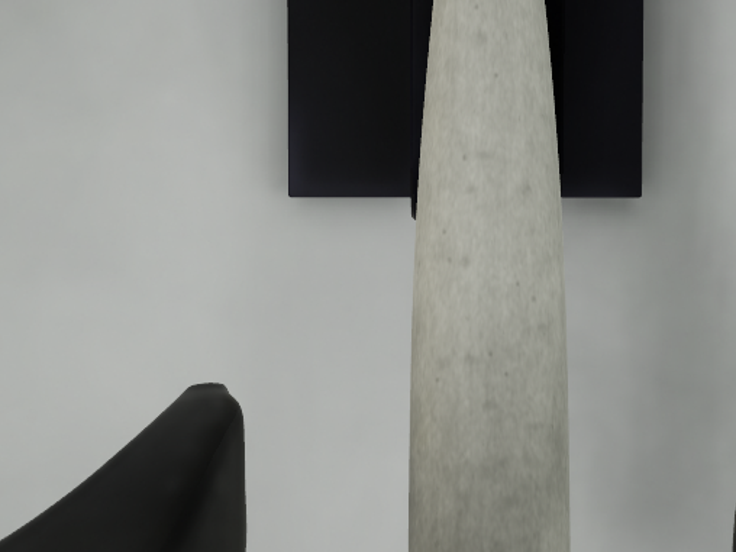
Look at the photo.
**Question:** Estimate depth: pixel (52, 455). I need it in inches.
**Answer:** about 11.5 in

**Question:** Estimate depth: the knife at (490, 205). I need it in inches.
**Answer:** about 5.4 in

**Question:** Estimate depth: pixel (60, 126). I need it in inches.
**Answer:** about 11.2 in

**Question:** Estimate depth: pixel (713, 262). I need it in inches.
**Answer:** about 11.0 in

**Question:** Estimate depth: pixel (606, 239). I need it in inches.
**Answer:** about 11.1 in

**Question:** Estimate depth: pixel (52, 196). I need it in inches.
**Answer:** about 11.3 in

